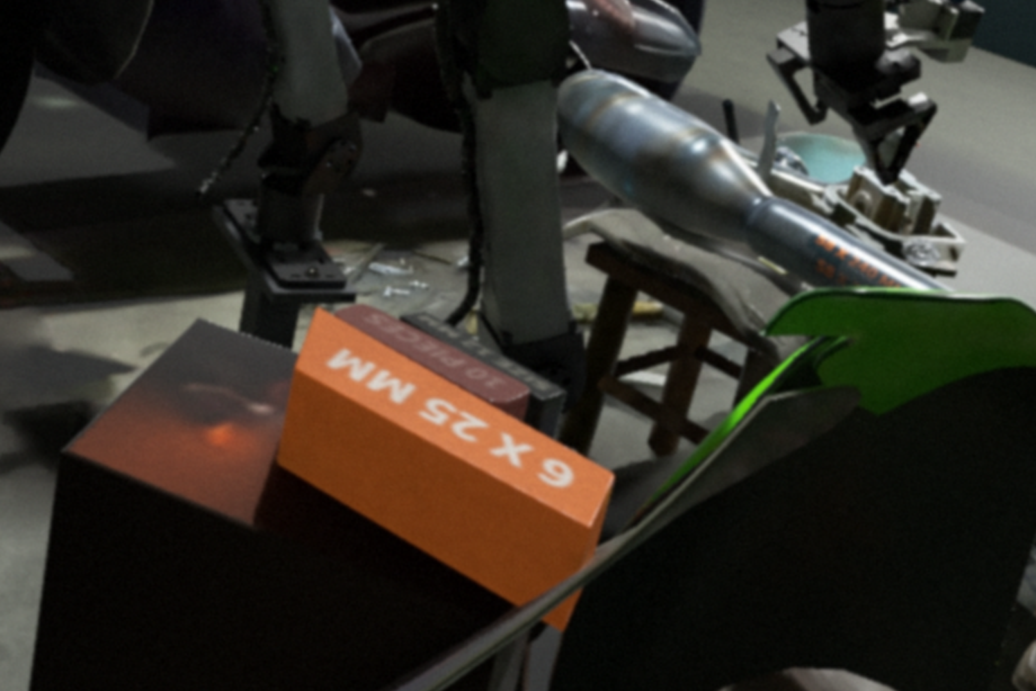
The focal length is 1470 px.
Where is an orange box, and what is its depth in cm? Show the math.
Position in the image: (425, 466)
Edges: (397, 534), (474, 397)
Apparent size = √((474 − 397)² + (534 − 397)²) = 157 px
Physical size ≈ 6.5 cm
Depth = focal length × physical size ÷ apparent size = 1470 × 6.5 ÷ 157 = 60.9 cm
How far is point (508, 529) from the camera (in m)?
0.55
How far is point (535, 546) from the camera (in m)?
0.54
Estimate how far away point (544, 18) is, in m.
0.94
